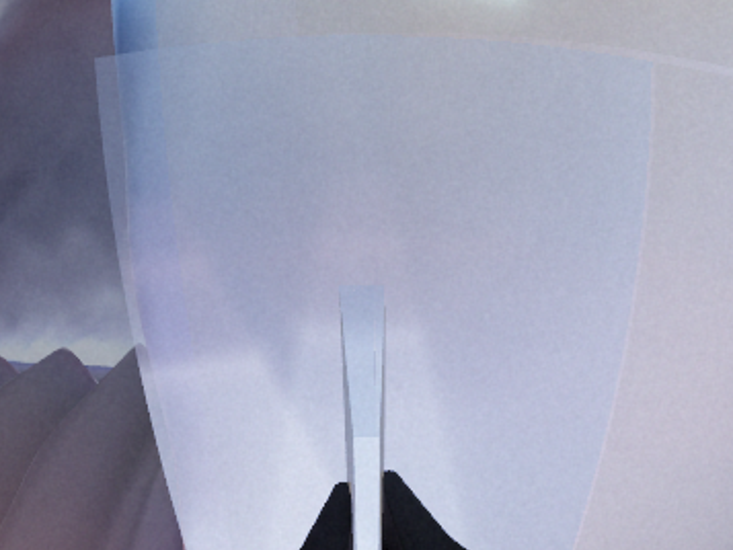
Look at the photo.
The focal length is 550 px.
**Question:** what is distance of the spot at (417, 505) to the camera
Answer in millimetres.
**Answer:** 85 millimetres

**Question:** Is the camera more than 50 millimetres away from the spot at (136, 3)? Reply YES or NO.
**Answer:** YES

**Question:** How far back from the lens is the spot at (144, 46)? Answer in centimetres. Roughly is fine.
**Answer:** 10 centimetres

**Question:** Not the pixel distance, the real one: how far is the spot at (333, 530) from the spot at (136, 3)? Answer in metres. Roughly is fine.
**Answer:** 0.11 metres

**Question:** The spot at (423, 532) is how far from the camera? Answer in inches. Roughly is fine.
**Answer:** 3 inches

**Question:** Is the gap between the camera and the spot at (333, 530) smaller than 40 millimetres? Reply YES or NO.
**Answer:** NO

